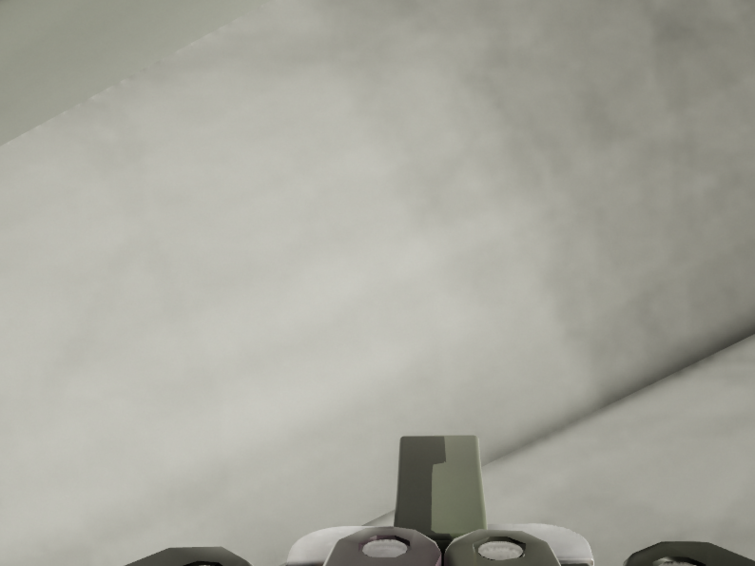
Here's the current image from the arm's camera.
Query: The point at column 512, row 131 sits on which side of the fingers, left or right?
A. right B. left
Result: A
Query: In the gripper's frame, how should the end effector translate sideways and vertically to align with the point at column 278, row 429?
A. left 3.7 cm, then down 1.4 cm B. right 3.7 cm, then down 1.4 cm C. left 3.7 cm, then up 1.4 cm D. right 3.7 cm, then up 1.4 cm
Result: A
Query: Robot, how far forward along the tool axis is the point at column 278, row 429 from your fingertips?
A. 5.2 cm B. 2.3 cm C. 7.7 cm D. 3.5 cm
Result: C
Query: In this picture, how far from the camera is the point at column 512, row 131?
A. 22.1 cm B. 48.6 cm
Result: A
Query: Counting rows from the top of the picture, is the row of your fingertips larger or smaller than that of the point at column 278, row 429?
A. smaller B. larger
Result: B
